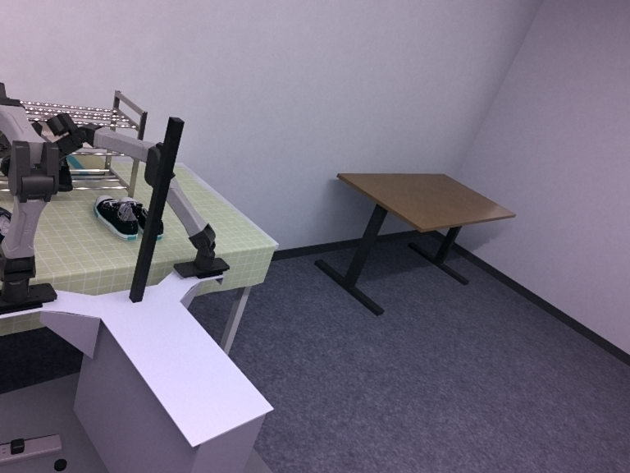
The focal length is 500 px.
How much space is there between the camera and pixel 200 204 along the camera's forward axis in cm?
225.7

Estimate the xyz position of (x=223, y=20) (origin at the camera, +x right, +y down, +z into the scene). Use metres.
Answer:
(-0.427, -1.006, 2.357)

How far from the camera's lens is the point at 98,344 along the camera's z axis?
4.919 ft

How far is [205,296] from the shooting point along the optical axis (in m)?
2.968

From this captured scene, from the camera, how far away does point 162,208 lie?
1398 millimetres

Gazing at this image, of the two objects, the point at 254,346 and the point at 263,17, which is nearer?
the point at 263,17

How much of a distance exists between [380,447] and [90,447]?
133.4 cm

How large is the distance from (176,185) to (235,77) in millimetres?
1106

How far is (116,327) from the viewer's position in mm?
1403

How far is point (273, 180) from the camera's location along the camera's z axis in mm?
3177

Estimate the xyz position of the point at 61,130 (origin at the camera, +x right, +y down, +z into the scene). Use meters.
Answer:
(-0.803, -0.334, 1.600)

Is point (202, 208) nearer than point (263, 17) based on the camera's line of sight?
Yes

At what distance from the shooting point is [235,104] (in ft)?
8.725

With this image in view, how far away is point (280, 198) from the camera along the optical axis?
3.319m

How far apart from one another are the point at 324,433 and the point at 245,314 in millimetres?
884

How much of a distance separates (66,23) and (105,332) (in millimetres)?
1225

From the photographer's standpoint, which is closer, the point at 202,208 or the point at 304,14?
the point at 202,208

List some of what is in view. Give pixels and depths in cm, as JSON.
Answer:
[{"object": "black canvas shoe", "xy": [102, 209], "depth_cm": 185.1}, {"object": "metal shoe rack", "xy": [43, 112], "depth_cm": 174.0}]
